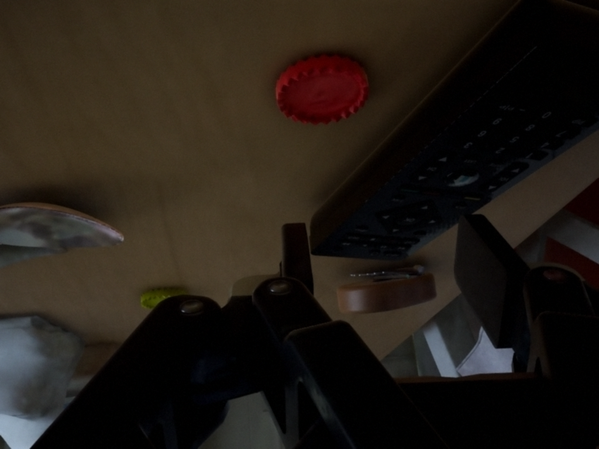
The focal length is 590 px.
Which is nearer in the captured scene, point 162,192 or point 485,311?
point 485,311

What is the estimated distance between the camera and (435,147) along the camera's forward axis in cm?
20.3

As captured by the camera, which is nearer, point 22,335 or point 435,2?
point 435,2

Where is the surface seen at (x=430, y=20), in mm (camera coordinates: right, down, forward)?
(41, -64, 183)

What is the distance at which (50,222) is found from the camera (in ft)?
0.919

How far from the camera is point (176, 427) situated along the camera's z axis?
0.120 m

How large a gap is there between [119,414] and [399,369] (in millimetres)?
1467

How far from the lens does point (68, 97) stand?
0.201 meters

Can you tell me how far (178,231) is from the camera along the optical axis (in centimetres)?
31.1

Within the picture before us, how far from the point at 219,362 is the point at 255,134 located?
0.131 metres

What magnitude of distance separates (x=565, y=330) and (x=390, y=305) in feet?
0.860

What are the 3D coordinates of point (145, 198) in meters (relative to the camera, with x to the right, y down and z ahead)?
(-0.072, -0.012, 0.274)

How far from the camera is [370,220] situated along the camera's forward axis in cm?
25.6

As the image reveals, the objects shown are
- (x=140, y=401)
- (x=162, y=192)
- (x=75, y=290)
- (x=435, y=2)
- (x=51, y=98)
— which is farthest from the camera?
(x=75, y=290)

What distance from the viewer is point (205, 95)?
0.679 feet

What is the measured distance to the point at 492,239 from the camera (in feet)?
0.492

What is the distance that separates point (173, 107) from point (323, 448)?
0.155m
